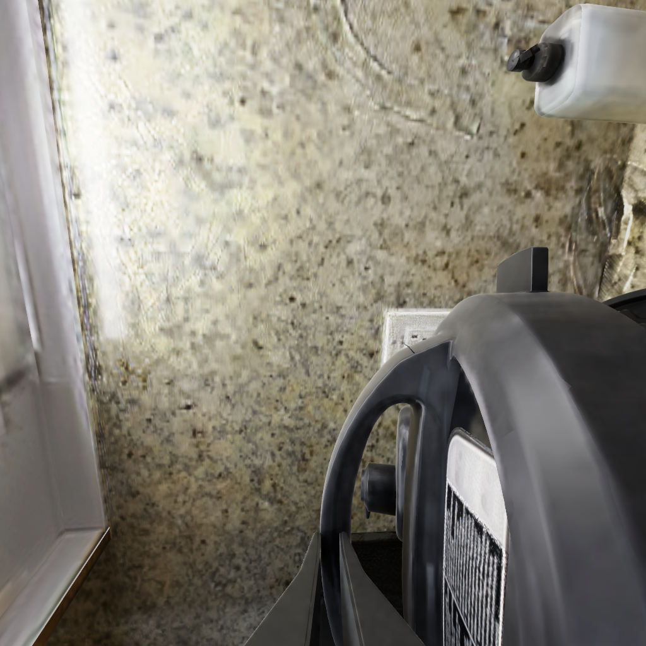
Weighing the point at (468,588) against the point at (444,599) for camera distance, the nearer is the point at (468,588).
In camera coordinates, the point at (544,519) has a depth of 73 mm.
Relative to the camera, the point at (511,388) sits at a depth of 93 mm.
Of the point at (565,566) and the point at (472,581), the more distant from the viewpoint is the point at (472,581).
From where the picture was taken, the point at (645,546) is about 61 mm away.
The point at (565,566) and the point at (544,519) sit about 8 mm from each other.
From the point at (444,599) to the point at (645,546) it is 99 mm.
